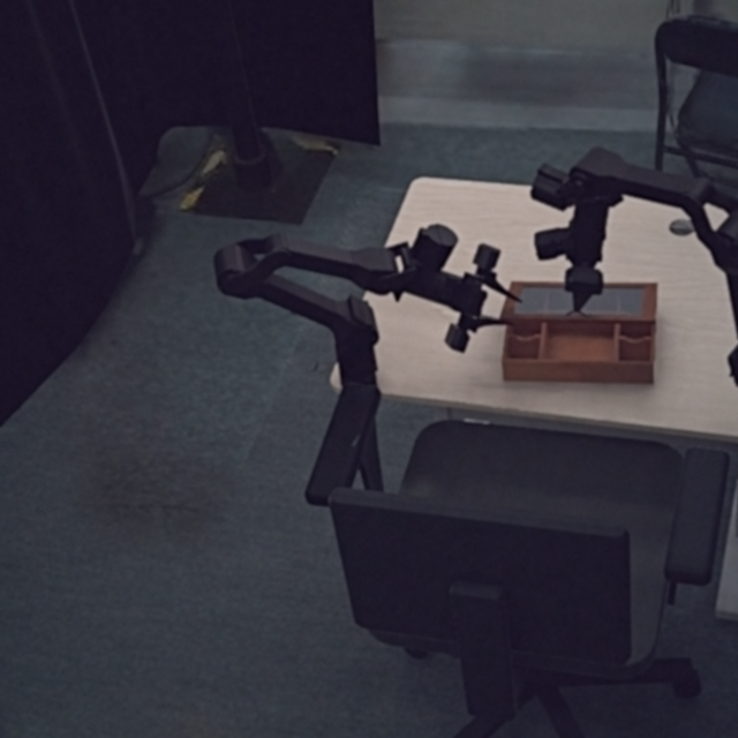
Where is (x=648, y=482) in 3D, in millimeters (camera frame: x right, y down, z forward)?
(487, 198, 2779)

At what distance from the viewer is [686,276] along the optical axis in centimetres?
291.9

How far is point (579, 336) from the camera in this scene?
9.315 ft

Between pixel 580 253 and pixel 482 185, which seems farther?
pixel 482 185

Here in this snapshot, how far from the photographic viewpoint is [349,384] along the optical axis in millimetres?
2720

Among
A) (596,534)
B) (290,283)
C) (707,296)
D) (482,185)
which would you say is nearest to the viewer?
(596,534)

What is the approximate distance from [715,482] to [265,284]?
30.95 inches

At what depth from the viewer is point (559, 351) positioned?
2.818m

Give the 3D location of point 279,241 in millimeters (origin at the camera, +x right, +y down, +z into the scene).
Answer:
(-145, -206, 2584)

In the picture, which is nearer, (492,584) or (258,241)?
(492,584)

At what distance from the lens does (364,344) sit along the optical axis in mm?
2717

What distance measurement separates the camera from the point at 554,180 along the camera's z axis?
256.7 cm

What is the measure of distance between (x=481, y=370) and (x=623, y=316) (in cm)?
27.9

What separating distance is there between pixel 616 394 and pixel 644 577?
0.315m

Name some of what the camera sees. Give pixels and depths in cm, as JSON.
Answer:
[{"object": "office chair", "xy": [519, 556], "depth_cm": 228.3}, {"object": "folding chair", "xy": [684, 45], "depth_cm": 342.7}]

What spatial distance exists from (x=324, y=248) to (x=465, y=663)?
70.8 centimetres

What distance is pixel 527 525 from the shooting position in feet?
7.342

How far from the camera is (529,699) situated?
300.4 centimetres
